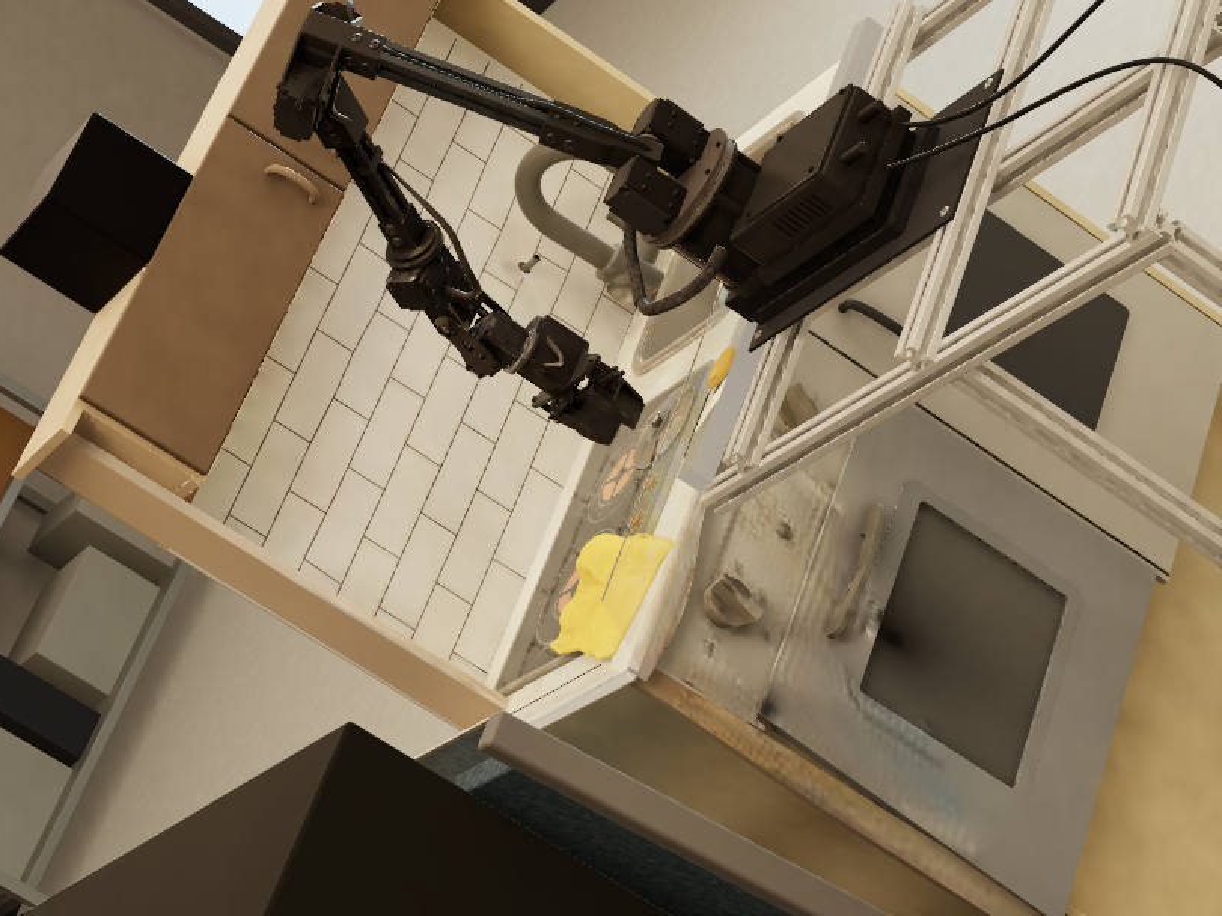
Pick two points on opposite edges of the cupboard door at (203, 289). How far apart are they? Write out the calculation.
Actual size ≈ 11.5 cm
Endpoints: (150, 262), (277, 328)
Size in pixels = sqrt((277 - 150)^2 + (328 - 262)^2) = 143 px
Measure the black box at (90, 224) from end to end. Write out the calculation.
Actual size ≈ 14.5 cm
Endpoints: (51, 287), (142, 142)
Size in pixels = sqrt((142 - 51)^2 + (287 - 142)^2) = 171 px
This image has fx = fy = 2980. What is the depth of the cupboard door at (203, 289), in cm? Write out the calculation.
Distance from the camera = focal length * actual size / size in pixels = 2980 * 11.5 / 143 = 239.7 cm
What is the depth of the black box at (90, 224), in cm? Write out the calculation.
Distance from the camera = focal length * actual size / size in pixels = 2980 * 14.5 / 171 = 252.7 cm
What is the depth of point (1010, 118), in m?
1.971
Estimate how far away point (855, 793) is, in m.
2.300
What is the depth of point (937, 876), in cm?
231.0
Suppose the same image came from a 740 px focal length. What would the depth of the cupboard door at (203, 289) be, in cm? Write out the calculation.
Distance from the camera = focal length * actual size / size in pixels = 740 * 11.5 / 143 = 59.5 cm
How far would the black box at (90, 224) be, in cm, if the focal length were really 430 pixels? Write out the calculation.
Distance from the camera = focal length * actual size / size in pixels = 430 * 14.5 / 171 = 36.5 cm
